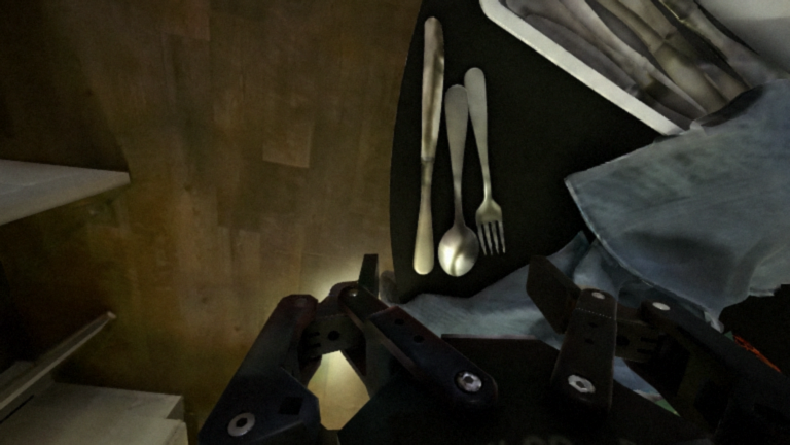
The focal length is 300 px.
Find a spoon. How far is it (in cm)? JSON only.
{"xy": [455, 243], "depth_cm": 27.6}
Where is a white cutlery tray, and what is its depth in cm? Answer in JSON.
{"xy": [527, 32], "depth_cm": 19.2}
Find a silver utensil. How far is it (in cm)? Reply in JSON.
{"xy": [693, 78], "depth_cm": 24.1}
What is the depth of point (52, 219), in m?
1.049
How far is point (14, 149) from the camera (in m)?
0.959
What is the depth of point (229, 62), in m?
0.879
